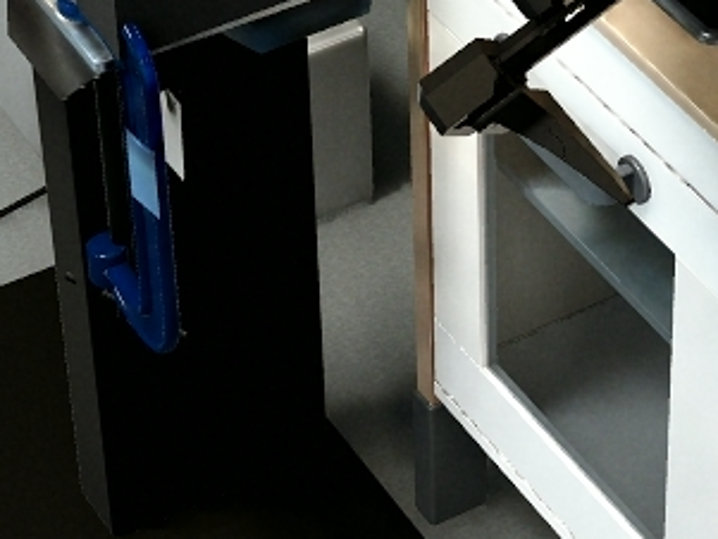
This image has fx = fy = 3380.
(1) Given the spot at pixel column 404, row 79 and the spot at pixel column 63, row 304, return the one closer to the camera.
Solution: spot at pixel column 63, row 304
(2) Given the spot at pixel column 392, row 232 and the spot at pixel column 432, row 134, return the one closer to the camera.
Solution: spot at pixel column 432, row 134
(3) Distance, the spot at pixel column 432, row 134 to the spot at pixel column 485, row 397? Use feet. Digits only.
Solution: 0.6
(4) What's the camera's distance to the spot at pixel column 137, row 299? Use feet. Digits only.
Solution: 6.8
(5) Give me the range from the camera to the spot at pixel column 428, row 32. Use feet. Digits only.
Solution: 6.6
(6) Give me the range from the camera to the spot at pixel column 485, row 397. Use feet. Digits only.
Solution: 7.0
